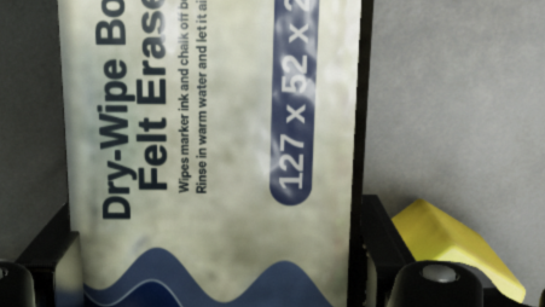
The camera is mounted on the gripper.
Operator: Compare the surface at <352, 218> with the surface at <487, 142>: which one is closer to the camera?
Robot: The surface at <352, 218>, by the look of it.
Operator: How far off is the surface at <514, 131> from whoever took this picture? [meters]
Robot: The depth is 0.217 m.
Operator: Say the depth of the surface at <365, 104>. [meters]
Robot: That's 0.108 m.
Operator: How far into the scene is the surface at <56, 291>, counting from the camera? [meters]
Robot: Approximately 0.100 m.
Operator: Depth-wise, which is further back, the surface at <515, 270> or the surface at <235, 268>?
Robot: It's the surface at <515, 270>.
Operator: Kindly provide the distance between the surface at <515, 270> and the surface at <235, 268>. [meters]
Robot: 0.148 m
